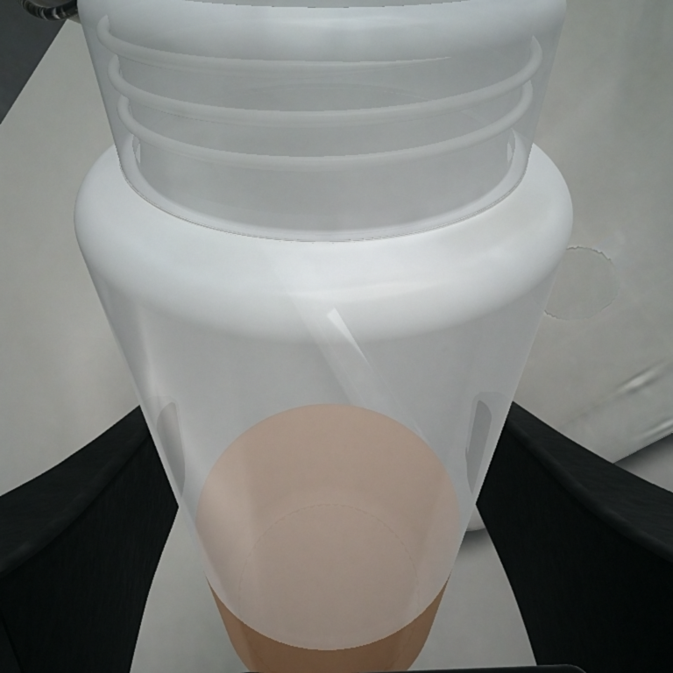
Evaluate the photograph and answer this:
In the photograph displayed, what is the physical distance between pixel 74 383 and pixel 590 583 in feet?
1.206

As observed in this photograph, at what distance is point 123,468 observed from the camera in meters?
0.086

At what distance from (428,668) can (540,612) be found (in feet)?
0.500

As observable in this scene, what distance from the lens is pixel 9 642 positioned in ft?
0.175

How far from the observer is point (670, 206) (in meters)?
0.158

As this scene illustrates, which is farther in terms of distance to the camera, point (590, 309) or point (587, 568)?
point (590, 309)

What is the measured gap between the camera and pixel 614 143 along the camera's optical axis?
6.55 inches

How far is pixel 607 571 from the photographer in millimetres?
68

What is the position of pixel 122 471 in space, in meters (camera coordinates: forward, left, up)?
(0.085, 0.036, -0.023)

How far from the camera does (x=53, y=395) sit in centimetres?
38.1

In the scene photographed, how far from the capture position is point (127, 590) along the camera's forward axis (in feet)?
0.284

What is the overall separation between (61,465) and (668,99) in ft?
0.623

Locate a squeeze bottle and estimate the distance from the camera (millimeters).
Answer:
(350,509), 71 millimeters

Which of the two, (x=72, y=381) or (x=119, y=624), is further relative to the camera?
(x=72, y=381)

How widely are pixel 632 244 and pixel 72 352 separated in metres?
0.350

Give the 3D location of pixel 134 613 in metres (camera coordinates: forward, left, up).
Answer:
(0.090, 0.035, -0.048)

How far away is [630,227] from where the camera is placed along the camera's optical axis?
0.539ft

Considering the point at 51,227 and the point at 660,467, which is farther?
the point at 51,227
